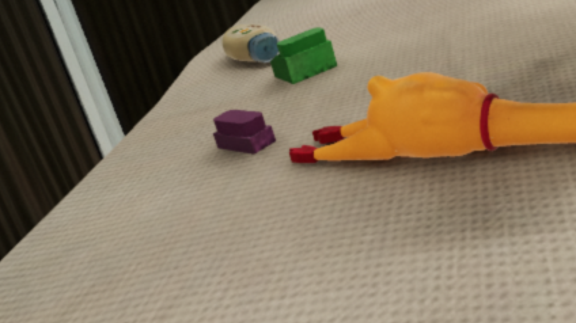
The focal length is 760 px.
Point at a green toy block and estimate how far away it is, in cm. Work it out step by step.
Pixel: (313, 42)
Endpoints: (271, 68), (332, 44)
Size in pixels = √((332 − 271)² + (68 − 44)²) = 66 px
True size ≈ 8.7 cm
Depth = focal length × true size / size in pixels = 760 × 8.7 / 66 = 100.2 cm
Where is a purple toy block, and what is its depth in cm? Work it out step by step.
Pixel: (250, 124)
Endpoints: (244, 109), (244, 153)
Size in pixels = 153 − 109 = 44 px
True size ≈ 4.7 cm
Depth = focal length × true size / size in pixels = 760 × 4.7 / 44 = 81.2 cm
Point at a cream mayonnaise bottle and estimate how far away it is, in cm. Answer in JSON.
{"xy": [238, 46], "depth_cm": 110.7}
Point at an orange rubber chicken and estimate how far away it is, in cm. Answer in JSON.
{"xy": [413, 121], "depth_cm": 61.0}
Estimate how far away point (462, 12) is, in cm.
102.1
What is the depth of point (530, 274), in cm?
45.4
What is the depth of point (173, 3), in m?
1.894
